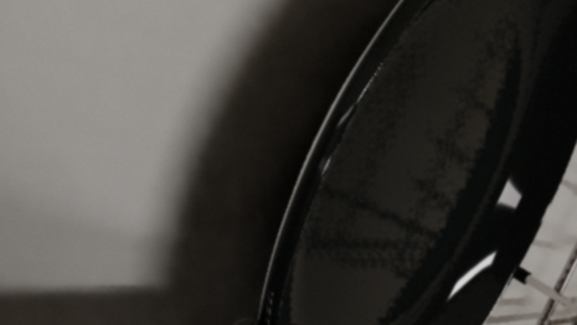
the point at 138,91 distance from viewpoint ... 12.7 cm
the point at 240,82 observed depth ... 14.5 cm
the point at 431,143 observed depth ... 19.6 cm
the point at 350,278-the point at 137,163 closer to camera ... The point at 137,163
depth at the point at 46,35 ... 10.9 cm
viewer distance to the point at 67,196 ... 12.4 cm
